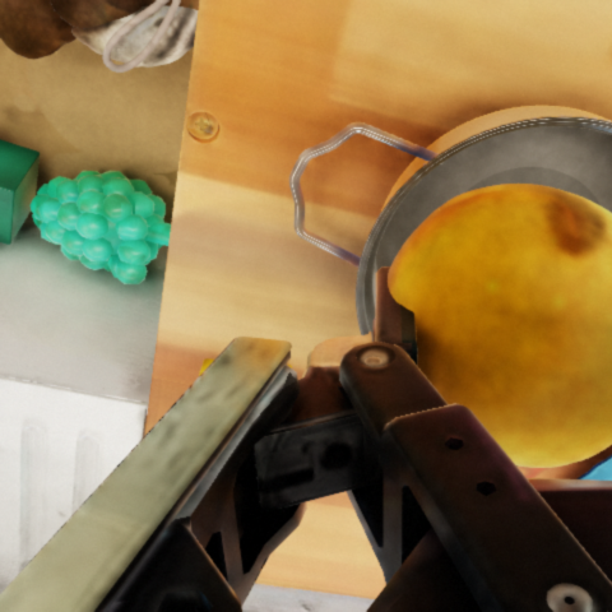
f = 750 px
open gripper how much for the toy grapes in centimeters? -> approximately 5.4 cm
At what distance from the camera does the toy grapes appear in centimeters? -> approximately 29.1 cm
